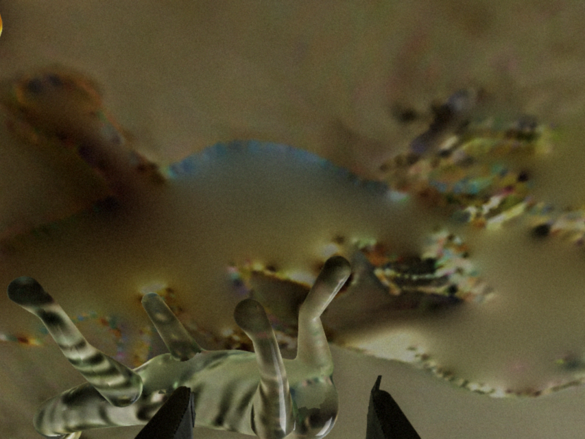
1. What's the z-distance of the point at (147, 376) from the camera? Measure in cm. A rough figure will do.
12 cm
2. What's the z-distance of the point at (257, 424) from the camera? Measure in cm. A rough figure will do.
11 cm
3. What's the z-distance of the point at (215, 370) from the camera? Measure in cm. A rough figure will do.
12 cm
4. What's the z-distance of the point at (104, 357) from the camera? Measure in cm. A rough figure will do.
11 cm
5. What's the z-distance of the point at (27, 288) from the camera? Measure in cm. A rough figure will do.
9 cm
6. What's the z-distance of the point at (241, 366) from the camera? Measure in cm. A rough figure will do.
12 cm
